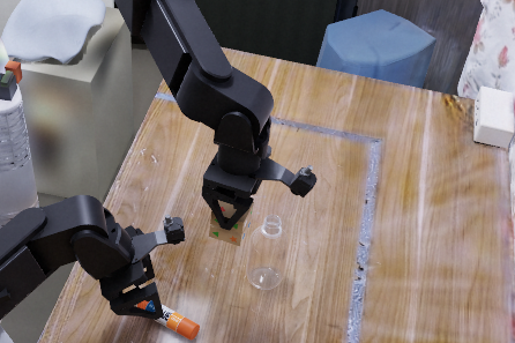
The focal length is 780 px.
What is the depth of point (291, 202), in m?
1.434
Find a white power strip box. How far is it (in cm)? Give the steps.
Position in the image: (487, 119)
Edge pixels: (474, 117), (513, 118)
Apparent size = √((513 - 474)² + (118 - 117)²) = 39 px
Real size ≈ 7.9 cm
Depth = focal length · real size / apparent size = 780 · 7.9 / 39 = 158.0 cm
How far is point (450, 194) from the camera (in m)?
1.503
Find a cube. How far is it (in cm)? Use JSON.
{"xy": [218, 232], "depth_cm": 110.3}
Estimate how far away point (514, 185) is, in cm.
138.6
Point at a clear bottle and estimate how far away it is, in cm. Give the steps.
Position in the image: (270, 267)
Edge pixels: (248, 248), (287, 255)
Apparent size = √((287 - 248)² + (255 - 248)²) = 40 px
Real size ≈ 6.3 cm
Depth = focal length · real size / apparent size = 780 · 6.3 / 40 = 122.8 cm
